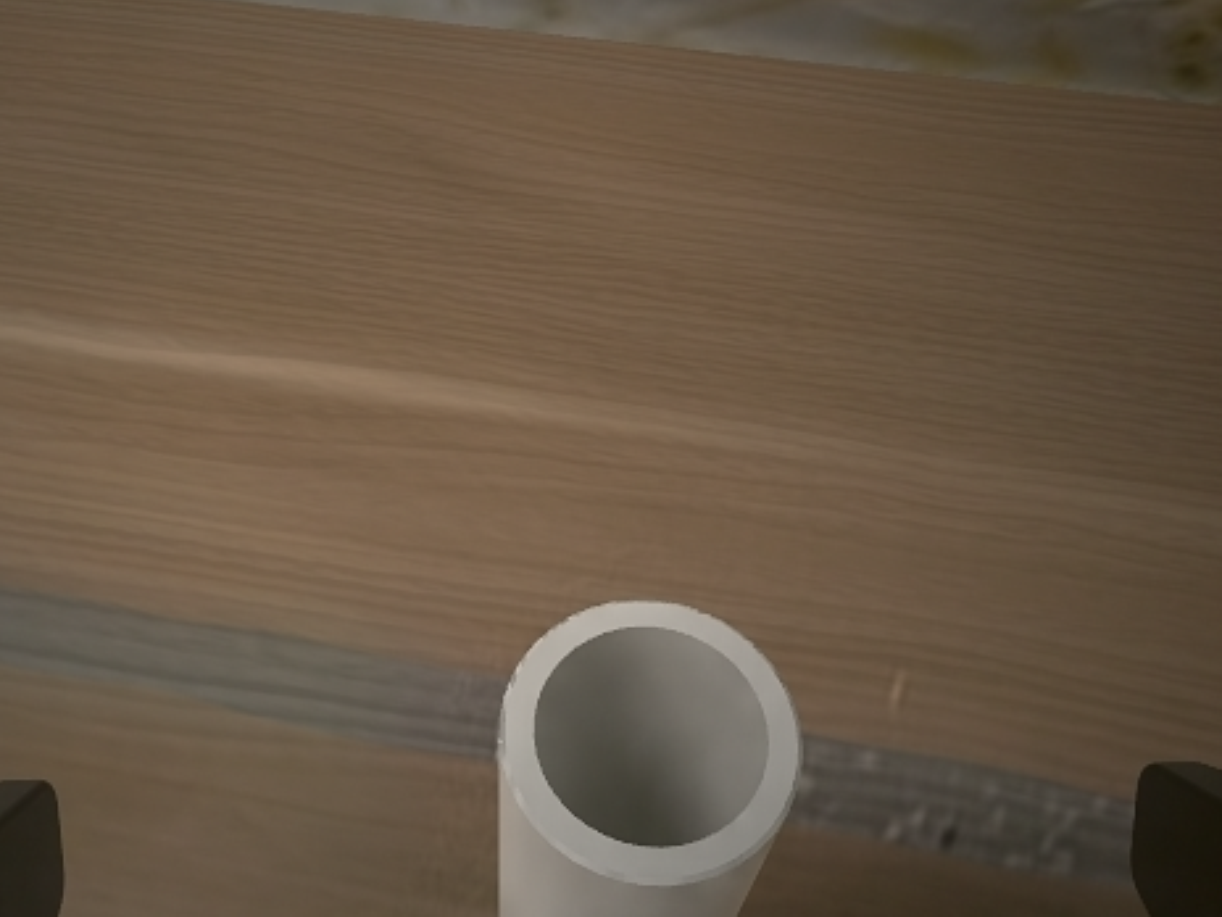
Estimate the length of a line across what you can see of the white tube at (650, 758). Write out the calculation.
Physical span ≈ 2.6 cm
Edge pixels: (498, 758), (803, 758)
Span in pixels = 803 - 498 = 305 px
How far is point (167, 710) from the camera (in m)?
0.33
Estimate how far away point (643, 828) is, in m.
0.17
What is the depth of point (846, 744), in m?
0.32
